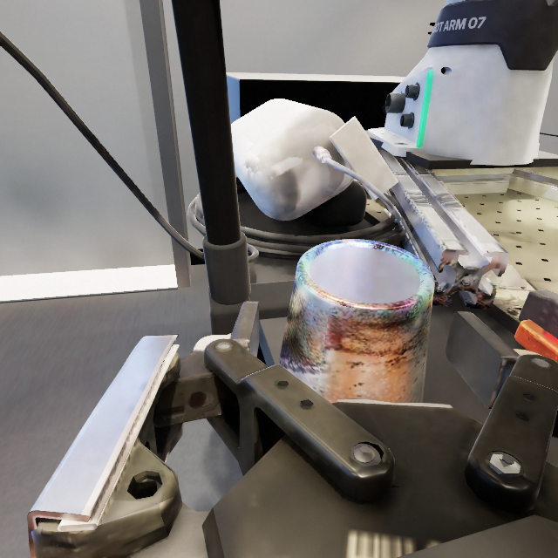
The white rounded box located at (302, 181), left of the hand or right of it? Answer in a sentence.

The white rounded box located at (302, 181) is positioned to the gripper's left.

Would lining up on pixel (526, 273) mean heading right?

Yes.

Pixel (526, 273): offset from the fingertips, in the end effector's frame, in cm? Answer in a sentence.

The gripper should go 14.5 cm to the right, 1.6 cm down and 10.7 cm forward.

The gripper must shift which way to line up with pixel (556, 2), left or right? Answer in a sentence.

With the gripper as reference, pixel (556, 2) sits to the right.

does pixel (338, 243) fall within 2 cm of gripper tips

No.

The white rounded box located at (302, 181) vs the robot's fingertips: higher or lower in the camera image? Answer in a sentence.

The white rounded box located at (302, 181) is higher in the camera image.

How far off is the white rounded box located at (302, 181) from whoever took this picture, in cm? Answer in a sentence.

The z-distance from the camera to the white rounded box located at (302, 181) is 28.8 cm.

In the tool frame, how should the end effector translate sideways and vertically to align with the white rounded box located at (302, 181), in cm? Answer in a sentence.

The gripper should go 1.9 cm to the left and 4.6 cm up.

